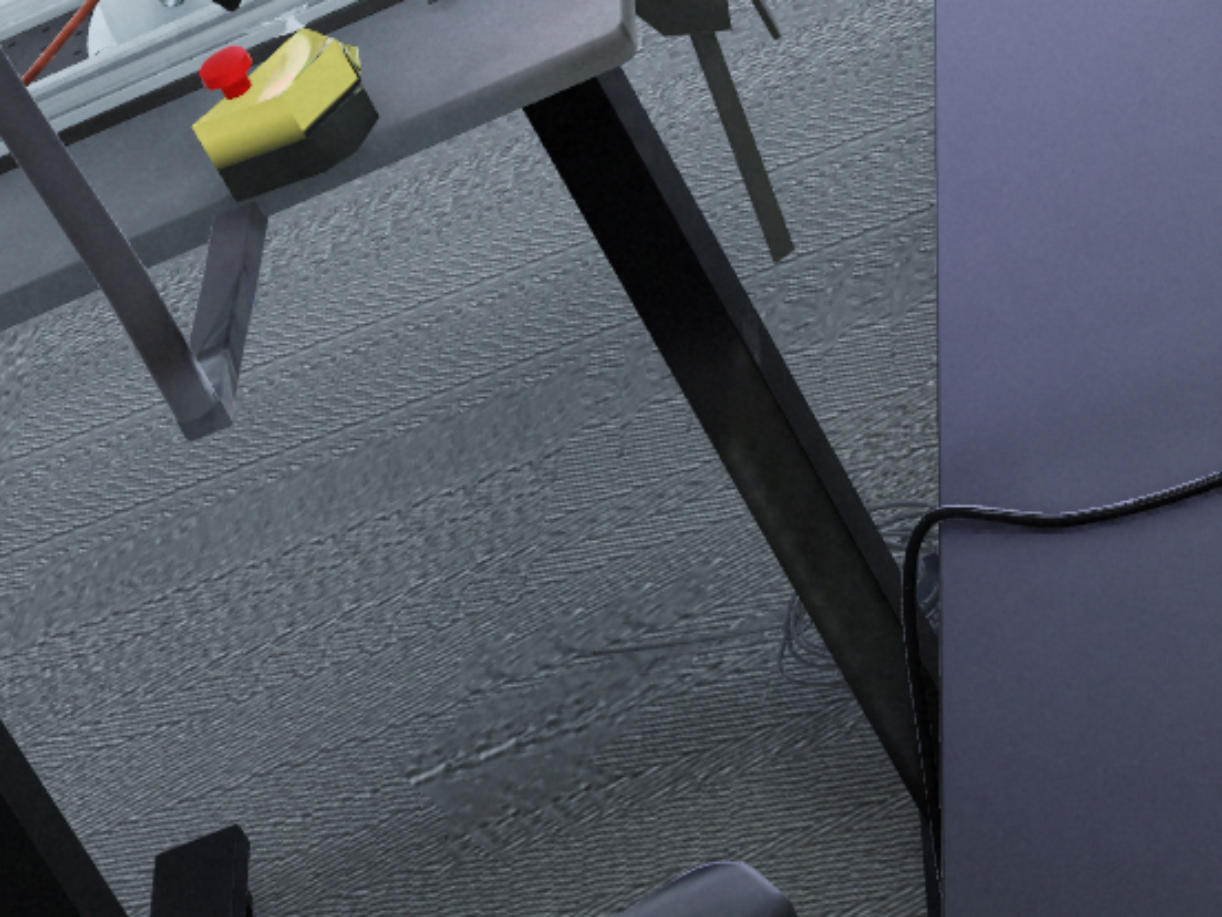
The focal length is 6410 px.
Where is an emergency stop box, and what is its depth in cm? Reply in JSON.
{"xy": [328, 111], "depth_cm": 389.8}
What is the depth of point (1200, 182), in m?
3.672
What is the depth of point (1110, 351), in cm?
357.5
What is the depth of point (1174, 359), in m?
3.538
